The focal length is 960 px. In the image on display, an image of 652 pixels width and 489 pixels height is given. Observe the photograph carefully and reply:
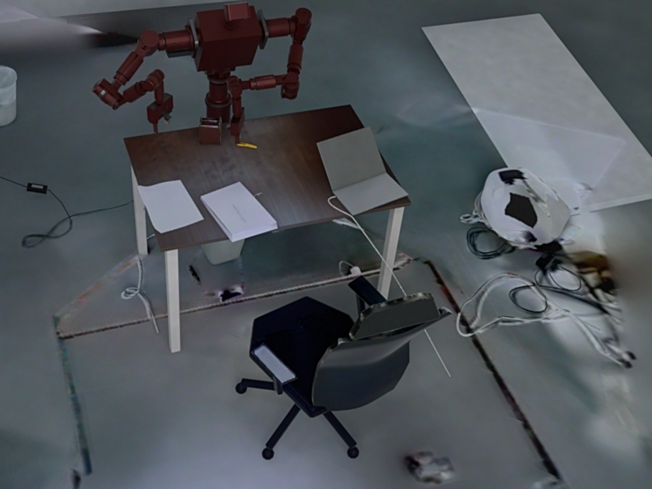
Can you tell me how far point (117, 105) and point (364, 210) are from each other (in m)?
1.241

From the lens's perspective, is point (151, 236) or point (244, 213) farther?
point (151, 236)

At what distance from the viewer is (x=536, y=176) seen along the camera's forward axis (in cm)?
569.7

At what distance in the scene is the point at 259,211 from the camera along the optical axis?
4392mm

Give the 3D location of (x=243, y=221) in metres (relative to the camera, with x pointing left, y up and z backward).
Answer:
(0.374, 0.102, -4.329)

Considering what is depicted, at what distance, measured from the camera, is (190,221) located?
434.0cm

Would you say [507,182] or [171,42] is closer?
[171,42]

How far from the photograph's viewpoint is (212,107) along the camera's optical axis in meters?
5.047

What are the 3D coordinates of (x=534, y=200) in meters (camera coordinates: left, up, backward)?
(-1.197, 0.250, -5.514)

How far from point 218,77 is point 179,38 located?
43.3 cm

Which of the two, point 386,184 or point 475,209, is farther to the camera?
point 475,209

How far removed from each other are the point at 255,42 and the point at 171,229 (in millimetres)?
1045

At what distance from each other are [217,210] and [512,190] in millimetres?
1939

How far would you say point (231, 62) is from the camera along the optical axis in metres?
4.797

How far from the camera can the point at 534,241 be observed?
5.500m

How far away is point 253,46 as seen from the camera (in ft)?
15.408

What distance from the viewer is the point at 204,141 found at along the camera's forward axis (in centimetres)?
473.7
